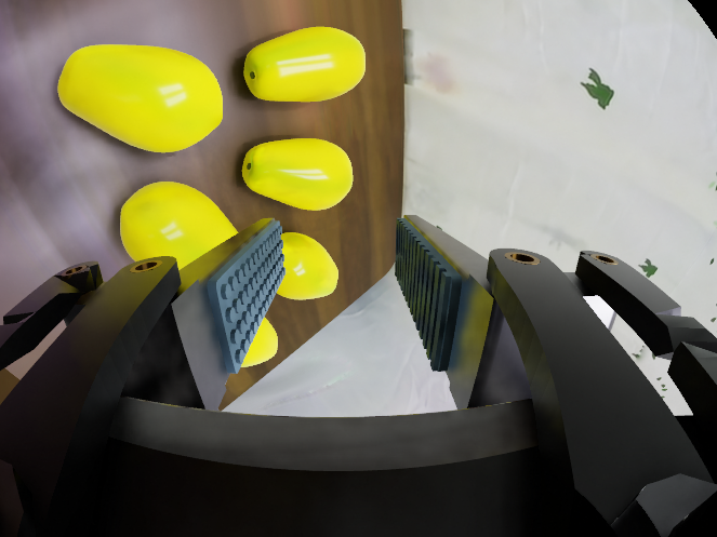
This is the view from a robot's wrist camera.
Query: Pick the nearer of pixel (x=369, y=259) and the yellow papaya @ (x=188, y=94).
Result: the yellow papaya @ (x=188, y=94)
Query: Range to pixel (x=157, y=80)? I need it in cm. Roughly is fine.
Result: 12 cm
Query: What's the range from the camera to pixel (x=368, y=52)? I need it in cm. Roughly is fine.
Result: 29 cm
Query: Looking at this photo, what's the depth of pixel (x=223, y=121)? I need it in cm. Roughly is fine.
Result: 22 cm
